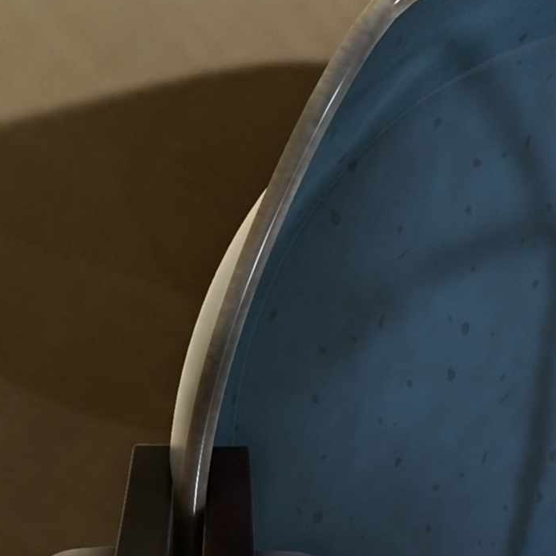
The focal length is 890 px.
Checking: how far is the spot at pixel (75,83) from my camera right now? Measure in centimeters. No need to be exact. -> The depth is 18 cm.
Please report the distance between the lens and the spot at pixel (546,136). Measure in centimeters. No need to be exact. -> Roughly 20 cm.
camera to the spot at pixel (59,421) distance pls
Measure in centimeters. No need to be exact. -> Depth: 19 cm.
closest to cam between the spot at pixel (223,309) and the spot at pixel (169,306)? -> The closer one is the spot at pixel (223,309).
